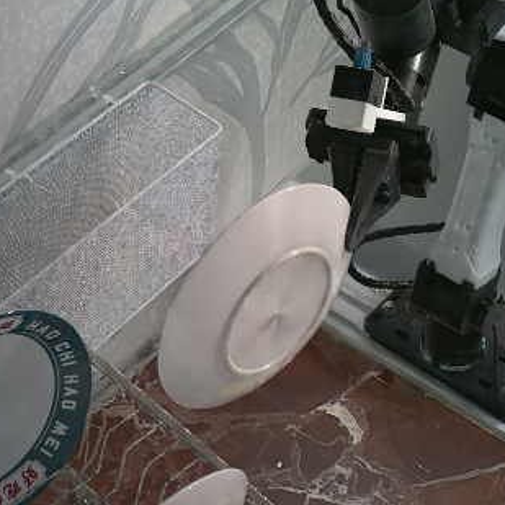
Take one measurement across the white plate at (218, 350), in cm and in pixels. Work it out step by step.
Real span ≈ 20.0 cm
Edge pixels: (176, 402), (336, 189)
Span in the image = sqrt((336 - 176)^2 + (402 - 189)^2) = 266 px
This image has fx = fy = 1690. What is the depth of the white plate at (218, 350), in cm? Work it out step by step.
Distance from the camera = focal length * real span / span in the image = 1690 * 20.0 / 266 = 127.1 cm
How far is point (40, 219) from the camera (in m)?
1.623
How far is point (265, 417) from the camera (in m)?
1.826
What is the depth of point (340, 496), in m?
1.757
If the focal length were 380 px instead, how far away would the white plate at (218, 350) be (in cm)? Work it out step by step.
Distance from the camera = focal length * real span / span in the image = 380 * 20.0 / 266 = 28.6 cm
